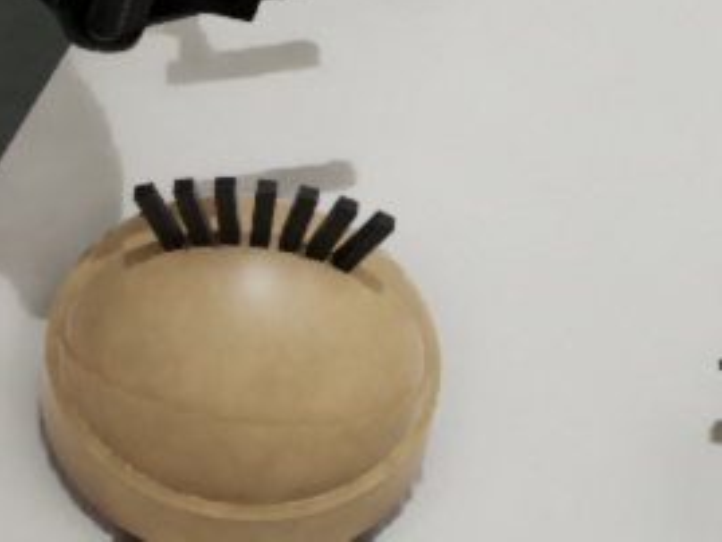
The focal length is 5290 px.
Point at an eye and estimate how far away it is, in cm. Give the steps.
Position in the image: (167, 414)
Opposite edges: (43, 359), (440, 359)
Size in pixels = 440 − 43 = 397 px
Real size ≈ 8.8 cm
Distance from the camera = focal length × real size ÷ size in pixels = 5290 × 8.8 ÷ 397 = 117.3 cm
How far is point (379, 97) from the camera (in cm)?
124.7
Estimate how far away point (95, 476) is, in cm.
116.2
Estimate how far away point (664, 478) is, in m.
1.18
